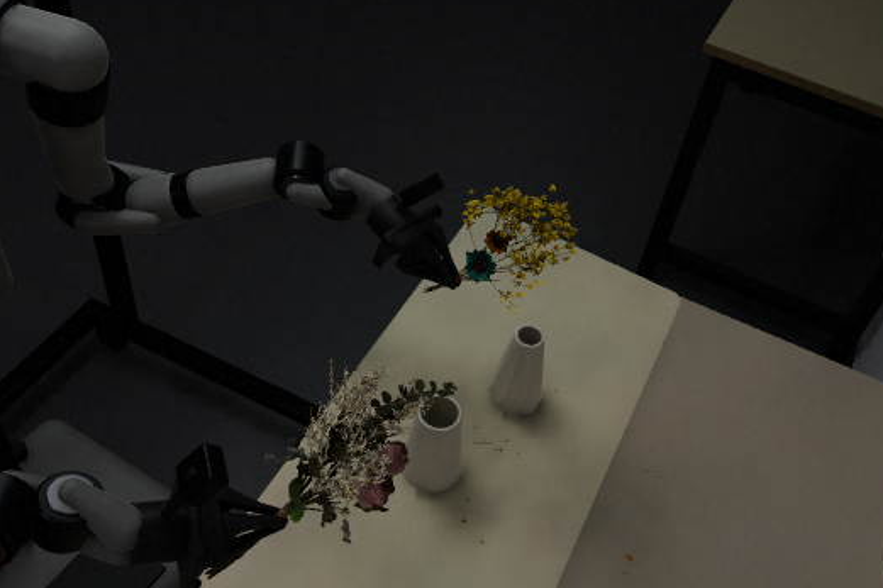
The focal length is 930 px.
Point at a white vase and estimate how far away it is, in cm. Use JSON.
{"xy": [524, 393], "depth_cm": 129.2}
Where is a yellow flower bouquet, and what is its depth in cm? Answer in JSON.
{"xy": [477, 268], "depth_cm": 112.8}
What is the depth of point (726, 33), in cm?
214.3
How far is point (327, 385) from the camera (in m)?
2.281
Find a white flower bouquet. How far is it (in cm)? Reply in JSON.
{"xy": [372, 487], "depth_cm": 85.3}
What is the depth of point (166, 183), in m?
1.233
